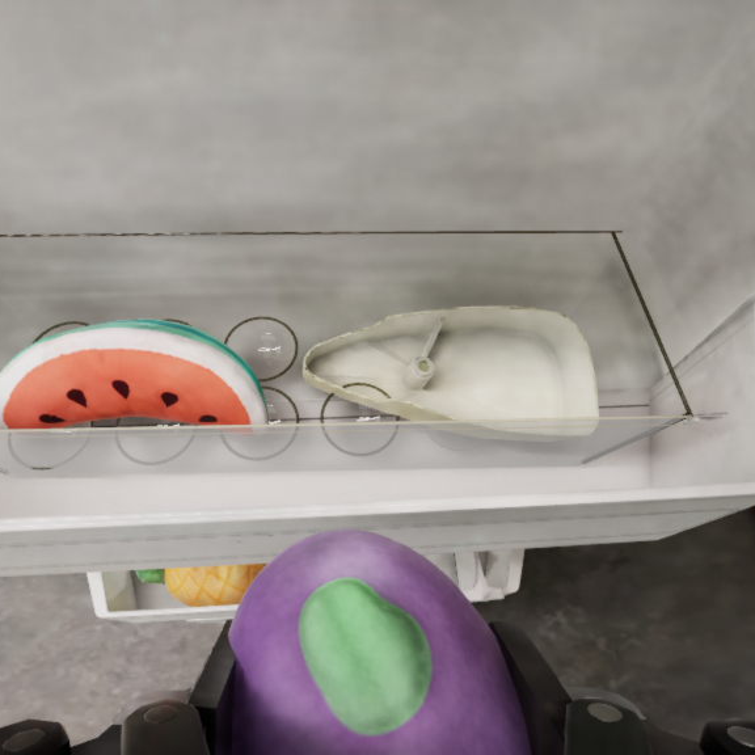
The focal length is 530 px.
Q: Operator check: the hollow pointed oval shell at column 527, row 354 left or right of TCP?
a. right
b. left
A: a. right
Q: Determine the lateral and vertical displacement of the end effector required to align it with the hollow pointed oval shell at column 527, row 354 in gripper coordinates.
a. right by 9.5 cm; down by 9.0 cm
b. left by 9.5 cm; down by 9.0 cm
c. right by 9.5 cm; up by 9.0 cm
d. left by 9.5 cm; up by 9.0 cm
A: c. right by 9.5 cm; up by 9.0 cm
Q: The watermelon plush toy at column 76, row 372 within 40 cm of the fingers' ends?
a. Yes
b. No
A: a. Yes
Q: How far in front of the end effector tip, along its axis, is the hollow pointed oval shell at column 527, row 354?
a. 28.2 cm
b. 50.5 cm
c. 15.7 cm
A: c. 15.7 cm
